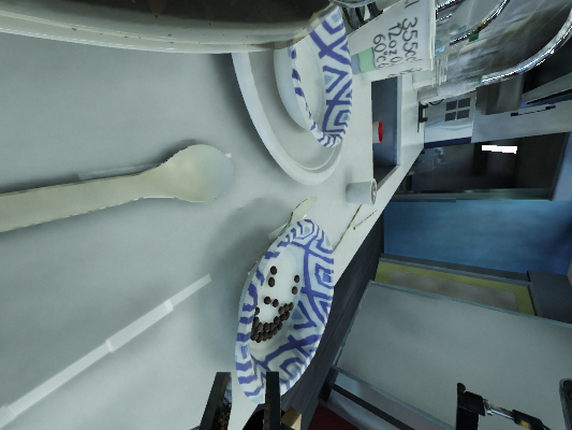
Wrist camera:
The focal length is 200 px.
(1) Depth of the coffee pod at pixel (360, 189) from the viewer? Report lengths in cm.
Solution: Close to 36.1 centimeters.
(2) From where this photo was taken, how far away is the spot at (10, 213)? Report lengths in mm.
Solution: It's roughly 69 millimeters from the lens.
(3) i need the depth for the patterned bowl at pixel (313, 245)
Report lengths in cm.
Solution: I'd estimate 22.2 centimeters.
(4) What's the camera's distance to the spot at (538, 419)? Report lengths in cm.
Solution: It's about 31.8 centimeters away.
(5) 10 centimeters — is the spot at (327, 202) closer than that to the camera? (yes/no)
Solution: No
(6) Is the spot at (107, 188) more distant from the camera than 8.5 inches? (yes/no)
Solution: No
